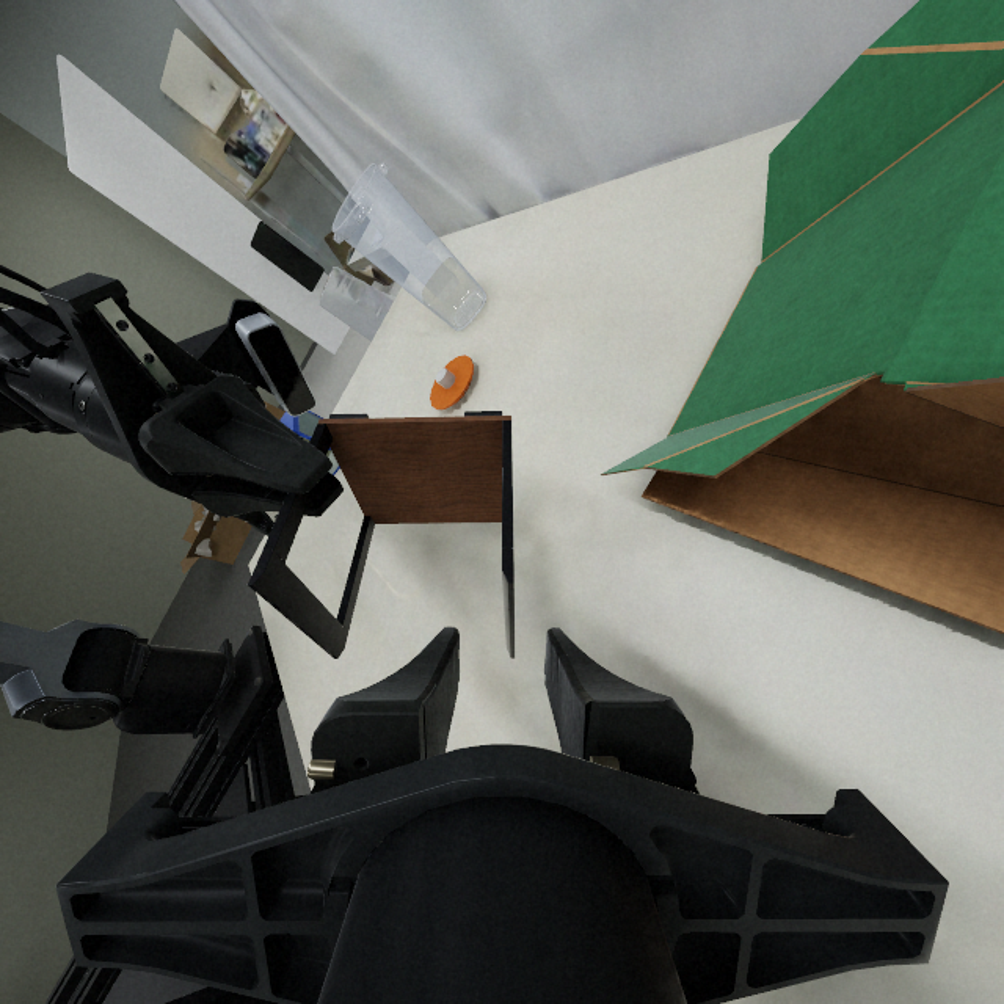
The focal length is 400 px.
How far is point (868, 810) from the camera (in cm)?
8.6
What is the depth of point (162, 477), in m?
0.208
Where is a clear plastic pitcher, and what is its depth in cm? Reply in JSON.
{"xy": [360, 225], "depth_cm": 40.2}
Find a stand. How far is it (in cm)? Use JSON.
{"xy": [402, 458], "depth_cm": 23.9}
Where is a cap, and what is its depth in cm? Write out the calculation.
Location: (452, 388)
Opposite edges: (438, 410), (465, 355)
Size in pixels = √((465 - 438)² + (410 - 355)²) = 61 px
Actual size ≈ 7.4 cm
Depth = focal length × actual size / size in pixels = 400 × 7.4 / 61 = 48.5 cm
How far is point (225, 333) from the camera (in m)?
0.253
